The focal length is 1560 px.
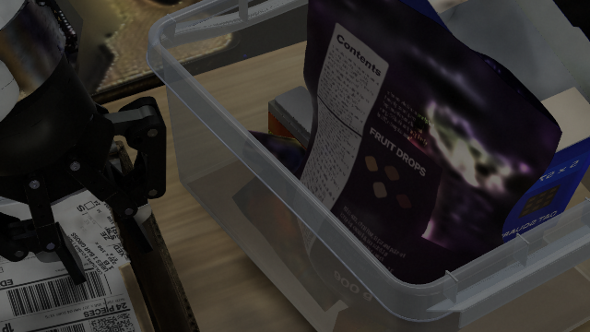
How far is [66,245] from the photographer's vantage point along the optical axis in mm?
939

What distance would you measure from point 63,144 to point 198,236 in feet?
1.00

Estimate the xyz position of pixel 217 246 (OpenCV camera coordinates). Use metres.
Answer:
(-0.057, 0.059, 1.137)

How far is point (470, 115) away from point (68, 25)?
56.2cm

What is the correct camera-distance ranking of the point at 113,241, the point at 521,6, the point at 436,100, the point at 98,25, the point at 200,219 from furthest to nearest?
1. the point at 98,25
2. the point at 200,219
3. the point at 521,6
4. the point at 113,241
5. the point at 436,100

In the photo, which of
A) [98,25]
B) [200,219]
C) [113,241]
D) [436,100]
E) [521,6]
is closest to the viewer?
[436,100]

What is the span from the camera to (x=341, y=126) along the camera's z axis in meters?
0.99

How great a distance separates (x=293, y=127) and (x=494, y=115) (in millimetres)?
292

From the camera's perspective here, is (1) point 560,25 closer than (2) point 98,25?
Yes

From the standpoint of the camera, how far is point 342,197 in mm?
1012

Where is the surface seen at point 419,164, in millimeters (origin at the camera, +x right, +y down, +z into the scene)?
(76, -1, 948)

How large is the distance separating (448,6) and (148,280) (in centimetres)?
27.7

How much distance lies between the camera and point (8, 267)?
0.98 m

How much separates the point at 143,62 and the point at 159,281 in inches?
16.12

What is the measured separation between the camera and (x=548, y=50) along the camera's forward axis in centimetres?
105.9

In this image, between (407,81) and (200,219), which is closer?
(407,81)

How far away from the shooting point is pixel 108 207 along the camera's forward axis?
40.14 inches

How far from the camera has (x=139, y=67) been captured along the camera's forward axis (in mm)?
1389

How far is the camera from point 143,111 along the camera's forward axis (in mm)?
898

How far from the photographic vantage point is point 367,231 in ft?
3.27

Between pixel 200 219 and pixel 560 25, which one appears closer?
pixel 560 25

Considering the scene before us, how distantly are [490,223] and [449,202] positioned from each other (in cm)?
2.9

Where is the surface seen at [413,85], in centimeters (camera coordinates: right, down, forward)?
(7.1, -4.8, 92.7)
